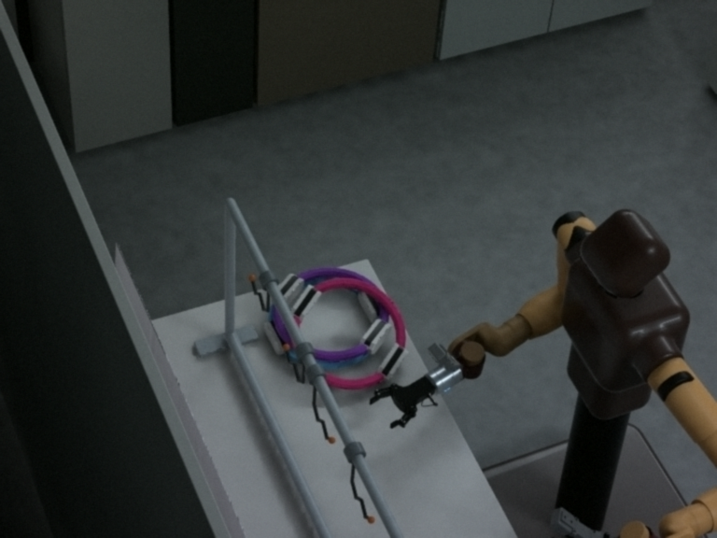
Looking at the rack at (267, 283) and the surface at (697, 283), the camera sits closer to the rack at (267, 283).
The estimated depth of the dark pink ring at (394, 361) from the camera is 4.42 m.
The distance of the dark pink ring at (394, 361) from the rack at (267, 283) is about 0.58 m.
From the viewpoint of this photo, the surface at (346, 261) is 5.61 m away.
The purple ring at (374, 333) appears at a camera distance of 4.44 m.
